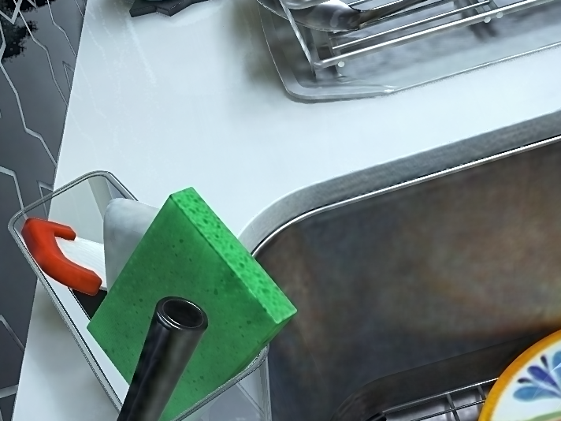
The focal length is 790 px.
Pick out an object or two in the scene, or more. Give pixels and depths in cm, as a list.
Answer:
- serving spoon (313, 17): 67.8 cm
- scrub brush (79, 258): 49.6 cm

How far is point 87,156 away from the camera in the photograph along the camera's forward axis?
2.223 feet

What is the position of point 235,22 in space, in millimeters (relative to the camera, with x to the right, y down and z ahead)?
(-45, -191, 808)

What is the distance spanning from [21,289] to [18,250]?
30 mm

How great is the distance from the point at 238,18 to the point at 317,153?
28.2 centimetres

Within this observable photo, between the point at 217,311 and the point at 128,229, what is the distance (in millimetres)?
79

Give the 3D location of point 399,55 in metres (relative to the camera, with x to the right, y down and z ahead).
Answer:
(0.099, -0.129, 0.660)

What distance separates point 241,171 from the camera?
23.51 inches

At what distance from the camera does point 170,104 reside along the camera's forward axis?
71.0 cm

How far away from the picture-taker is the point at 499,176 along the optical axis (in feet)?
1.882

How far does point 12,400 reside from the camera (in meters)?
0.469

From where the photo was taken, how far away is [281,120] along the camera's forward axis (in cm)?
63.8

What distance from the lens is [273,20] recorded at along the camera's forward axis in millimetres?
752

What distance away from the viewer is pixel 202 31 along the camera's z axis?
0.814 metres

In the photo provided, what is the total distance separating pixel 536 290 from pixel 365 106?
0.661 ft

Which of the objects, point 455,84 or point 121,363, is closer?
point 121,363

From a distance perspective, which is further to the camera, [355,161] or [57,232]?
[355,161]

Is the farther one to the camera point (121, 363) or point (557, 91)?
point (557, 91)
